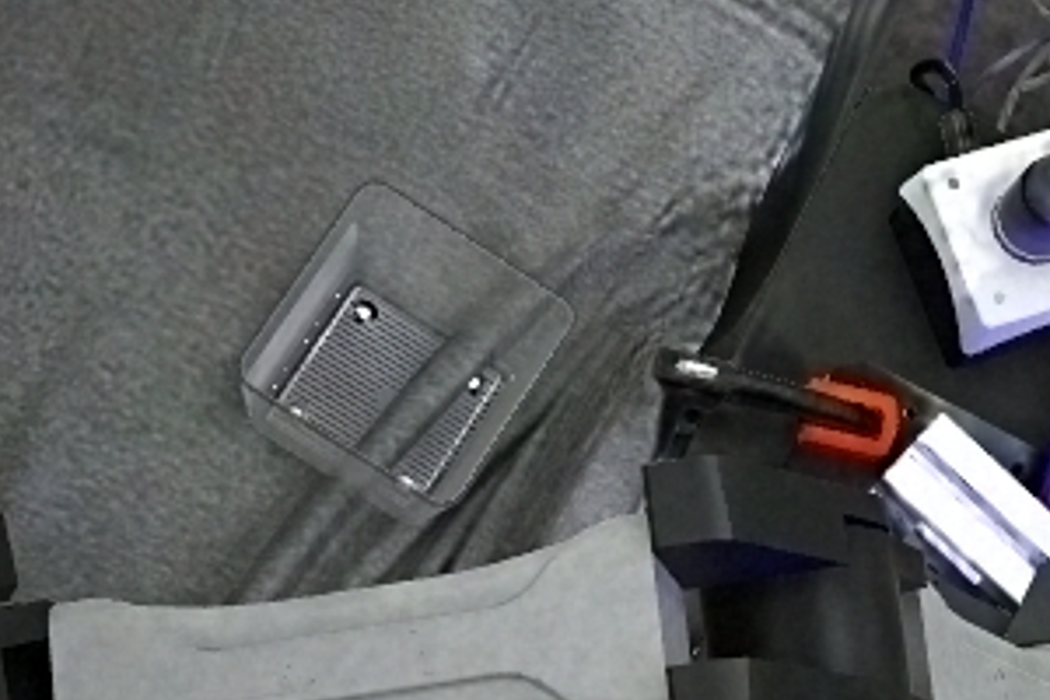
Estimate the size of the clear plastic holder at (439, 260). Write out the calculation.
Actual size ~ 11.2 cm
Edge pixels: (322, 471), (475, 238)
Apparent size = sqrt((475 - 322)**2 + (471 - 238)**2) = 279 px
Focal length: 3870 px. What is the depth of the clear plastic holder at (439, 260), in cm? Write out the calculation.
Depth = focal length * actual size / apparent size = 3870 * 11.2 / 279 = 155.4 cm
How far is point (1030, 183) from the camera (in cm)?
157.8
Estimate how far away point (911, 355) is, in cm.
165.7
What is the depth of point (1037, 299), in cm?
161.1
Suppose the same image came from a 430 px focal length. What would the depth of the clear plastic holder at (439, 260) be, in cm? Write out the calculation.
Depth = focal length * actual size / apparent size = 430 * 11.2 / 279 = 17.3 cm
